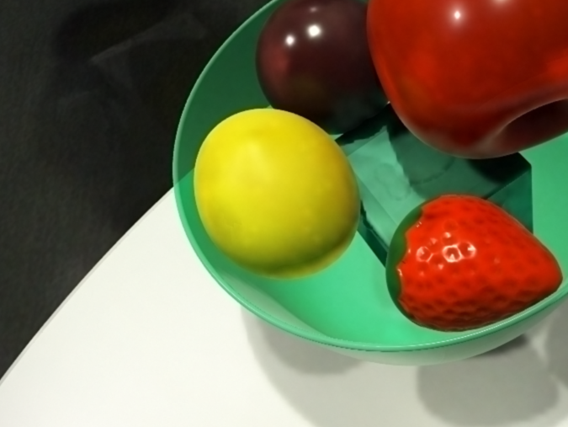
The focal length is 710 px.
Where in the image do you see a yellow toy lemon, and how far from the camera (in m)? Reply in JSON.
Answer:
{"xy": [276, 164], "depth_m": 0.208}

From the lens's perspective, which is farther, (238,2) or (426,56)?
(238,2)

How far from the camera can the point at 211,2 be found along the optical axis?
58.89 inches

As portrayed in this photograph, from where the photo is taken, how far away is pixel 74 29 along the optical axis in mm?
1575

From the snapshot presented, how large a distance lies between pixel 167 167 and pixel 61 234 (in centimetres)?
23.2

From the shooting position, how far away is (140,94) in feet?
4.666

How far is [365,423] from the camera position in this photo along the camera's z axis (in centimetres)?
26.3

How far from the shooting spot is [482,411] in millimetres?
253

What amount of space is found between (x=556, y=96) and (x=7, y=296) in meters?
1.236

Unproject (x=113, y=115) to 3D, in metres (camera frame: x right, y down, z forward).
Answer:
(-0.341, -0.195, 1.414)

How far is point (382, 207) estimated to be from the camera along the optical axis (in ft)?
0.794

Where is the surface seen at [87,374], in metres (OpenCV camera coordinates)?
(-0.085, 0.069, 0.305)

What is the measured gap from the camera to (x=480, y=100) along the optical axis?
18.7cm

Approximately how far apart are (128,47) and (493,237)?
1.412 metres

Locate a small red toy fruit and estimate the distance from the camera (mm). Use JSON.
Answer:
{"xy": [447, 275], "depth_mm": 187}

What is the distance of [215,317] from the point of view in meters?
0.301

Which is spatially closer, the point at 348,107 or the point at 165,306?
the point at 348,107

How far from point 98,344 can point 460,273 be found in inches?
7.24

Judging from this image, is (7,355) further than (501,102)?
Yes
